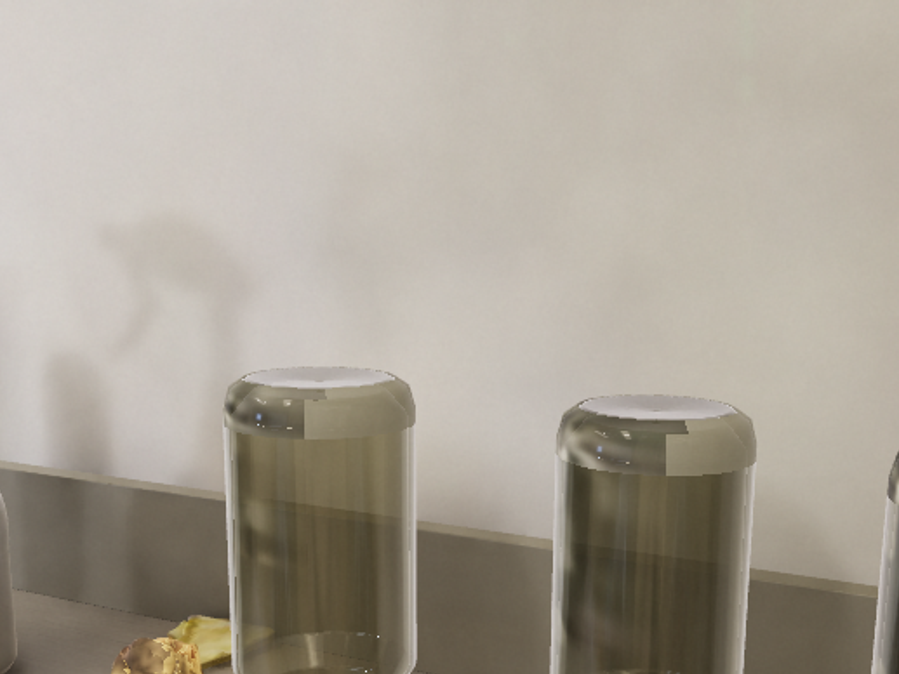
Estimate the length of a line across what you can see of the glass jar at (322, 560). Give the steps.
Real size ≈ 10.7 cm
Edges: (227, 560), (415, 560)
Apparent size = 415 - 227 = 188 px
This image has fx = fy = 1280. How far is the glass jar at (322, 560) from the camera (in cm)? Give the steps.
Depth = focal length * real size / apparent size = 1280 * 10.7 / 188 = 72.9 cm
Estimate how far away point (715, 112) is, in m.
0.721
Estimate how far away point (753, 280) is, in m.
0.731
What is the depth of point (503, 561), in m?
0.821
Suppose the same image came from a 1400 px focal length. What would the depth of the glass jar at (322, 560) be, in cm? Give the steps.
Depth = focal length * real size / apparent size = 1400 * 10.7 / 188 = 79.7 cm
